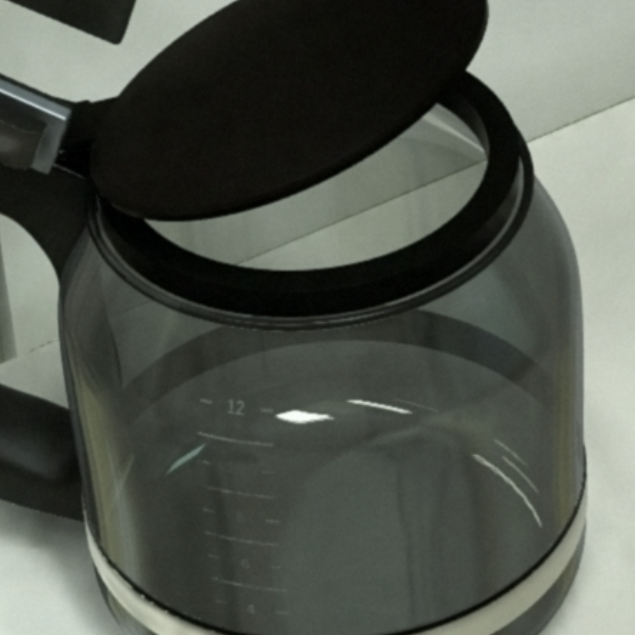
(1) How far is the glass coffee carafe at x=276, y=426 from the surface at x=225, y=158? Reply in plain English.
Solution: The distance of the glass coffee carafe at x=276, y=426 from the surface at x=225, y=158 is about 7.3 cm.
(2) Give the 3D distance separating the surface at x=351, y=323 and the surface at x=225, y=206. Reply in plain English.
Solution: The distance from the surface at x=351, y=323 to the surface at x=225, y=206 is 4.7 cm.
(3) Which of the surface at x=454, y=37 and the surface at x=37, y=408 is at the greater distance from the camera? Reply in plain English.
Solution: Comparing the surface at x=454, y=37 with the surface at x=37, y=408, the object at greater depth is the surface at x=37, y=408.
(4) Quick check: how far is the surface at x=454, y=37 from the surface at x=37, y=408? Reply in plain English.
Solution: The estimated distance from the surface at x=37, y=408 to the surface at x=454, y=37 is 21.0 cm.
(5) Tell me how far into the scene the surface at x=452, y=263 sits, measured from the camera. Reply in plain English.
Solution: The camera is separated from the surface at x=452, y=263 by 89.2 cm.
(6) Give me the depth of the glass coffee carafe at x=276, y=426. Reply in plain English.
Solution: Looking through the camera, the glass coffee carafe at x=276, y=426 is about 89.3 cm away.
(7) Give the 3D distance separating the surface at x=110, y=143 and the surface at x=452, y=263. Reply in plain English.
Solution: The distance from the surface at x=110, y=143 to the surface at x=452, y=263 is 10.2 cm.
